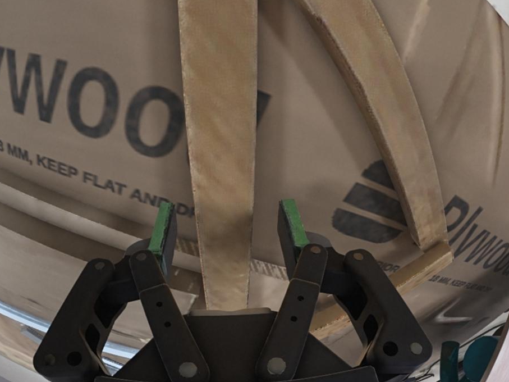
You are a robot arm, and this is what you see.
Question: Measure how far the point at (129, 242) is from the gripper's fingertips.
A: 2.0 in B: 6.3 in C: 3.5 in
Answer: C: 3.5 in

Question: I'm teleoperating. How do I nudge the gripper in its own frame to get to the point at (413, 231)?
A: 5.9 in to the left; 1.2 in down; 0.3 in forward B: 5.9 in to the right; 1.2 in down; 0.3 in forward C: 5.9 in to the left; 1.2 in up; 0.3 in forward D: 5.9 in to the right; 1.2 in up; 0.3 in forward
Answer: B: 5.9 in to the right; 1.2 in down; 0.3 in forward

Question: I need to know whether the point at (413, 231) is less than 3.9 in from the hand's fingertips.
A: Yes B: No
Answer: B: No

